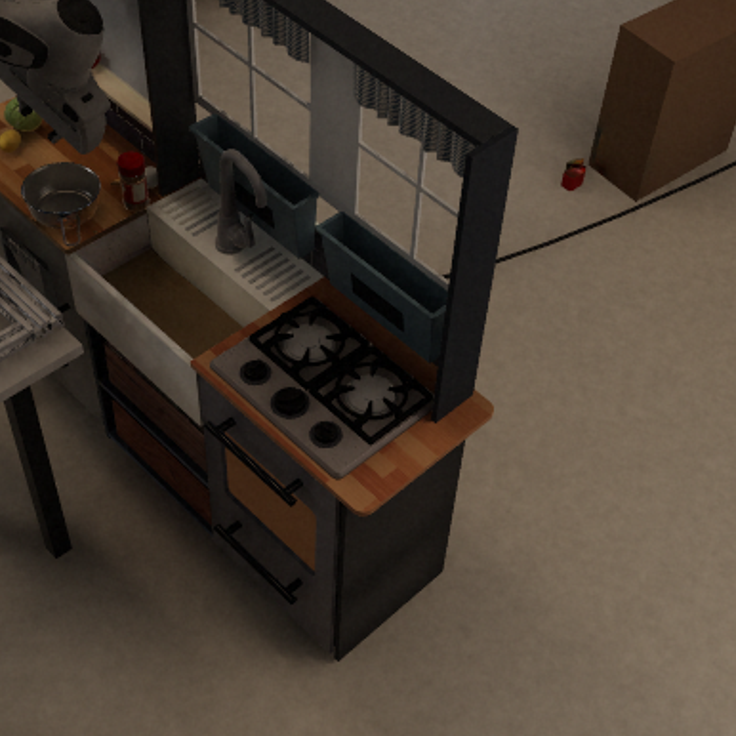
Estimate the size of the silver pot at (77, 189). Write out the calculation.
Physical span ≈ 13.0 cm
Edge pixels: (24, 180), (93, 214)
Apparent span = √((93 − 24)² + (214 − 180)²) = 77 px
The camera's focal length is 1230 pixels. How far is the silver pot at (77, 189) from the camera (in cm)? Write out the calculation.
Depth = focal length × physical span / apparent span = 1230 × 13.0 / 77 = 207.7 cm
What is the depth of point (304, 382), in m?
1.864
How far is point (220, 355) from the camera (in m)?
1.895
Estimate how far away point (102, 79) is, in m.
2.115
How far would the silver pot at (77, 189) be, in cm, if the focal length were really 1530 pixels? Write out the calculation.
Depth = focal length × physical span / apparent span = 1530 × 13.0 / 77 = 258.3 cm
